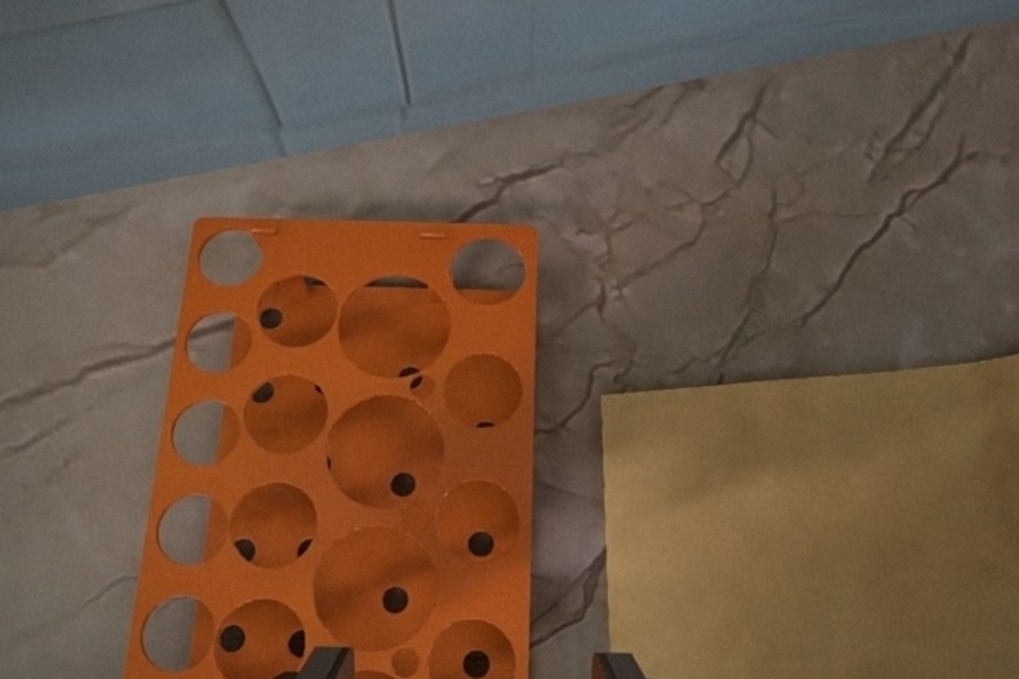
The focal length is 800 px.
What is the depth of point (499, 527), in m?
0.245
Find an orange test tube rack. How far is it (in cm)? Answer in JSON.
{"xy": [349, 563], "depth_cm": 24.2}
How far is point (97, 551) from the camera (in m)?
0.255
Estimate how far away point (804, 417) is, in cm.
26.3
